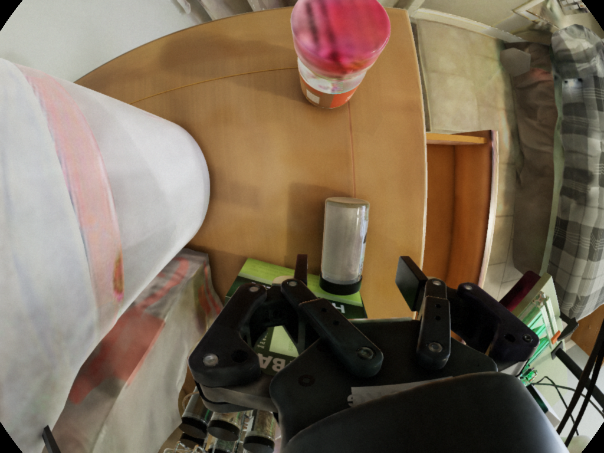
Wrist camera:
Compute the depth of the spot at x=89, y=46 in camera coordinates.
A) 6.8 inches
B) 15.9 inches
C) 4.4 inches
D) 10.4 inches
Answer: D
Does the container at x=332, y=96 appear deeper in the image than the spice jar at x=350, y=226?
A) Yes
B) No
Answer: B
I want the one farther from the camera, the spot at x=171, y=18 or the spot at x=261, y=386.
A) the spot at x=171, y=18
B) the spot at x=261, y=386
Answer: A
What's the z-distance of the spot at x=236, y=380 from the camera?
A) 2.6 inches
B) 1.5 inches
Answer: A
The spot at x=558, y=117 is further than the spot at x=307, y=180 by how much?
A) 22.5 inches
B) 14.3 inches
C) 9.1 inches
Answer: B
